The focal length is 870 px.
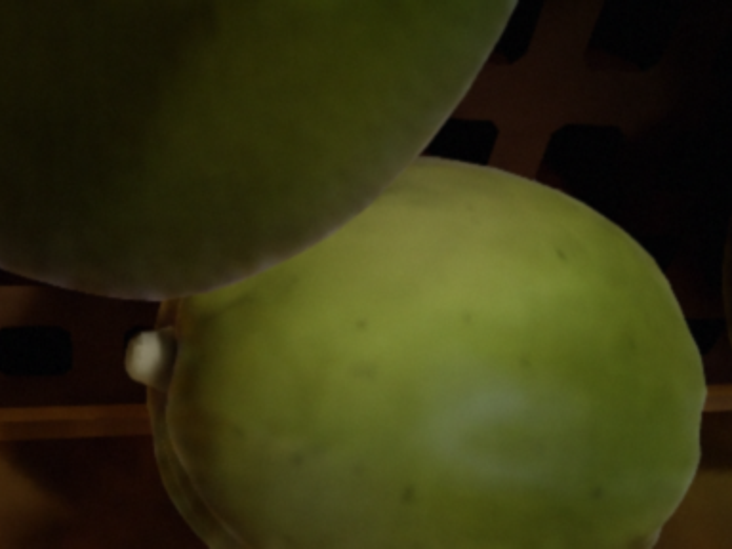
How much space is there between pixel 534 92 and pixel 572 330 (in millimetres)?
39

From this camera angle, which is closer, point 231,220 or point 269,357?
point 231,220

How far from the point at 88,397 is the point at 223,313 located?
6.0 cm

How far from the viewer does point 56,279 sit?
6.6 cm

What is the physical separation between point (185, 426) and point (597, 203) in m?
0.073

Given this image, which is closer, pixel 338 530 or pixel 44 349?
pixel 338 530

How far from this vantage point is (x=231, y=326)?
86 mm

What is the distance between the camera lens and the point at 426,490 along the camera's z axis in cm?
8.0

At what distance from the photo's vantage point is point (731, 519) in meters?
0.154

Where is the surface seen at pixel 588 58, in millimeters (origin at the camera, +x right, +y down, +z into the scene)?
(29, -28, 116)

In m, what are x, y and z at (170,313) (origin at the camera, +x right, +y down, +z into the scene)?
(-0.022, 0.004, 0.098)

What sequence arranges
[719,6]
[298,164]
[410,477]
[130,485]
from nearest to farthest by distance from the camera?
1. [298,164]
2. [410,477]
3. [719,6]
4. [130,485]

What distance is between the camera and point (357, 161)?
58mm

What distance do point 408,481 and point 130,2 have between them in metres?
0.052

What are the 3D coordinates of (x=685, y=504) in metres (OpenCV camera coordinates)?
(0.055, 0.040, 0.154)

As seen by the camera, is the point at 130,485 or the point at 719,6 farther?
the point at 130,485

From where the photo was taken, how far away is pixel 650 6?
0.382 ft

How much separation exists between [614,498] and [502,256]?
0.027m

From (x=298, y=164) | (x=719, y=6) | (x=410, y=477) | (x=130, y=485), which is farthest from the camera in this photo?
(x=130, y=485)

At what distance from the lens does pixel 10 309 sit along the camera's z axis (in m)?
0.121

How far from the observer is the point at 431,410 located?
0.263 feet

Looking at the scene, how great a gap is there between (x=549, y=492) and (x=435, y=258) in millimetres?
25

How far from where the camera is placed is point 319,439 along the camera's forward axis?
8.0 cm
